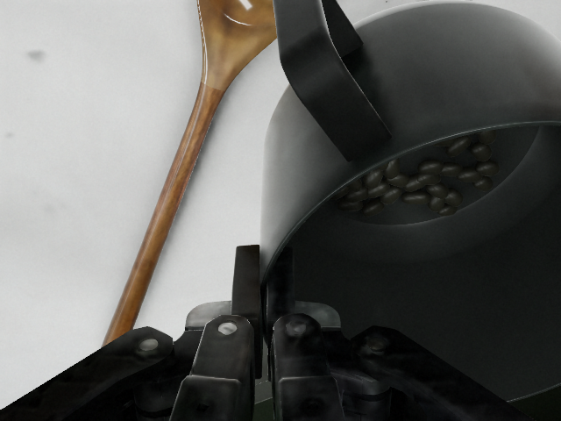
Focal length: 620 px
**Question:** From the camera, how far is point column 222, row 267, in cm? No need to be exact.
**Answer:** Estimated at 38 centimetres.

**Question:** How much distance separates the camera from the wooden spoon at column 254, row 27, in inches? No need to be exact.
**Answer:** Estimated at 11 inches.

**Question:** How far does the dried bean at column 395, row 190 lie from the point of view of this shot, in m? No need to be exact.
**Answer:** It's 0.25 metres away.

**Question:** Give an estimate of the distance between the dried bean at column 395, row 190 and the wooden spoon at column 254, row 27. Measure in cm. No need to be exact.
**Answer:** About 9 centimetres, straight-line.

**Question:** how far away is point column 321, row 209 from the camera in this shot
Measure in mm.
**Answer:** Roughly 264 millimetres.

